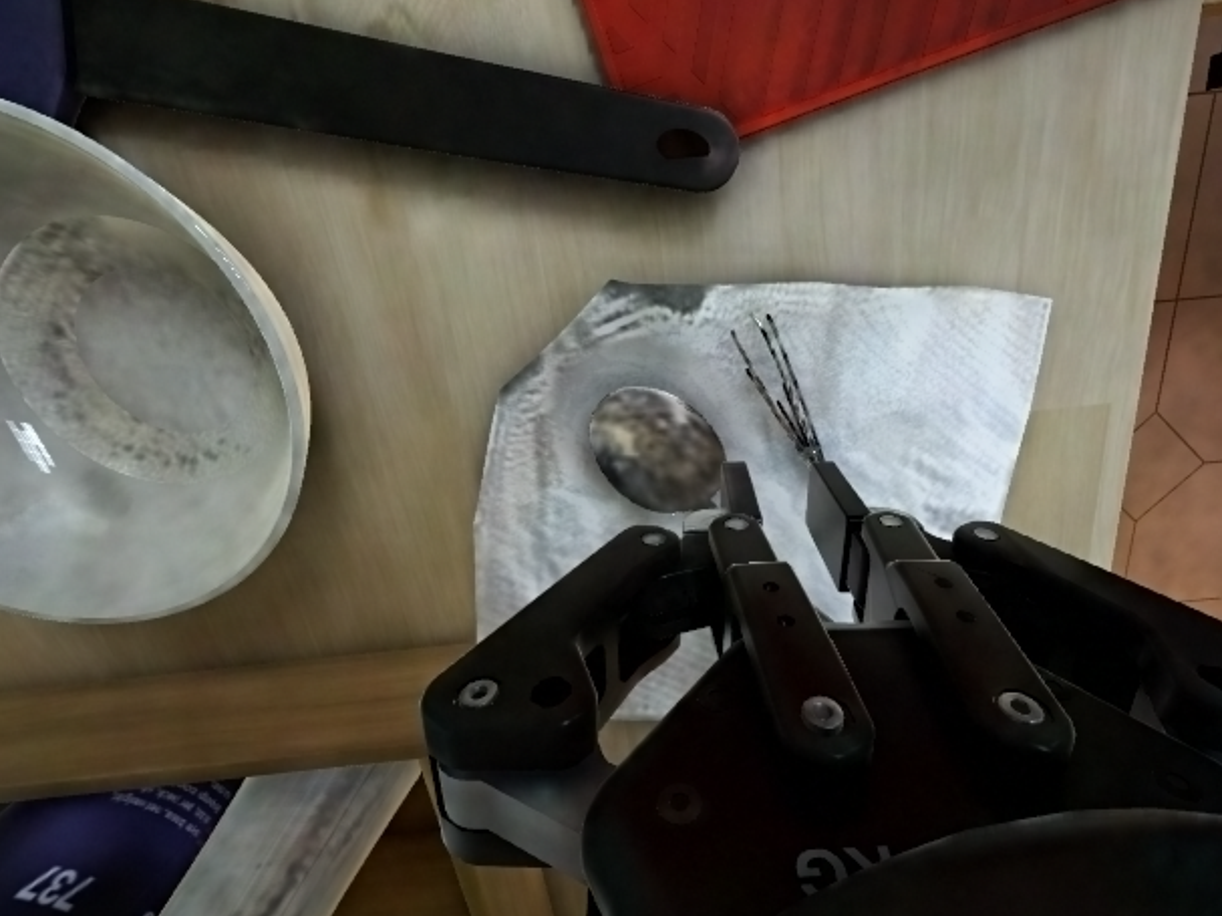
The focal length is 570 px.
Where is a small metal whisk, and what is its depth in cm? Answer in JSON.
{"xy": [806, 453], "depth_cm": 20.9}
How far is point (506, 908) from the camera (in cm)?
24.1
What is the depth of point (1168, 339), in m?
1.156
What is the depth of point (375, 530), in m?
0.225
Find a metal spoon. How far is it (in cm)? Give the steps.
Pixel: (635, 425)
Edge pixels: (592, 449), (724, 449)
Span in the image = 724 - 592 = 132 px
Actual span ~ 4.7 cm
Distance from the camera = focal length * actual span / span in the image = 570 * 4.7 / 132 = 20.3 cm
